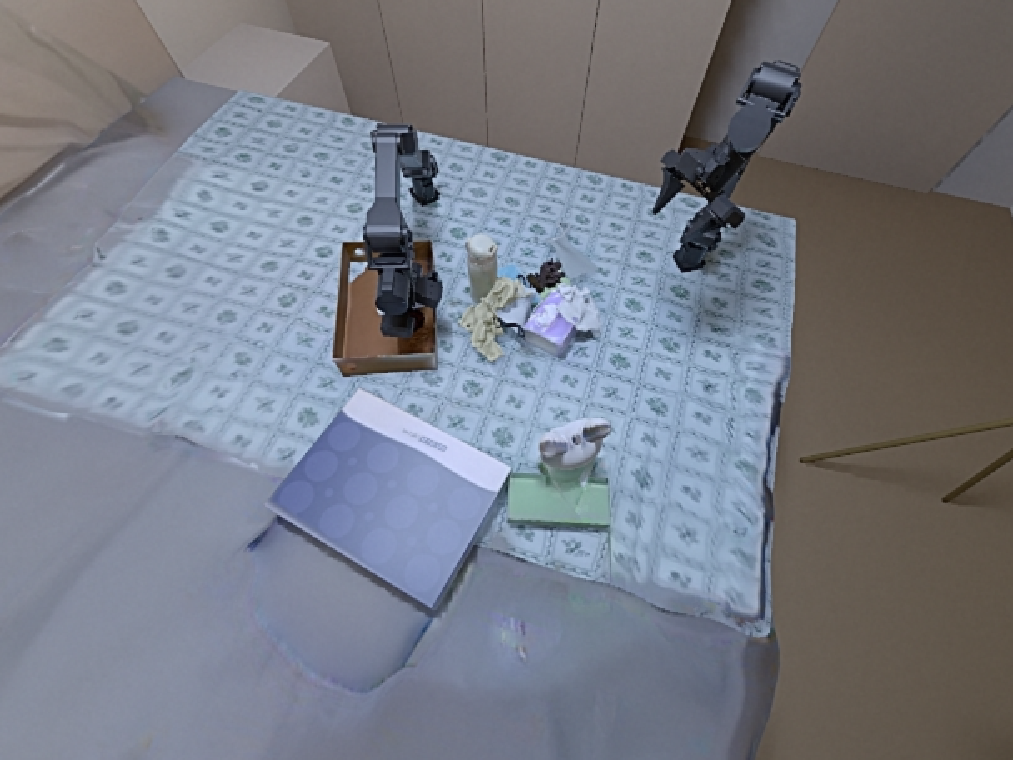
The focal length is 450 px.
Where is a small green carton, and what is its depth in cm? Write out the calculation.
Location: (530, 505)
Edge pixels: (508, 497), (609, 503)
Size in the image = √((609 - 508)² + (503 - 497)²) = 101 px
Physical size ≈ 19.1 cm
Distance = focal length · physical size / size in the image = 450 · 19.1 / 101 = 85.1 cm
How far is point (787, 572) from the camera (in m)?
1.42
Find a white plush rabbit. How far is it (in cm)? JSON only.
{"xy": [565, 460], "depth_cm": 78.4}
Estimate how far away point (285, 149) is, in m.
1.33
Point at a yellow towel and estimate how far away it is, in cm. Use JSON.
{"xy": [502, 287], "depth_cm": 100.3}
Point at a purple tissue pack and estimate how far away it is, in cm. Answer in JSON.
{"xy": [553, 335], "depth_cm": 98.7}
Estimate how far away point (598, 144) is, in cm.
205.7
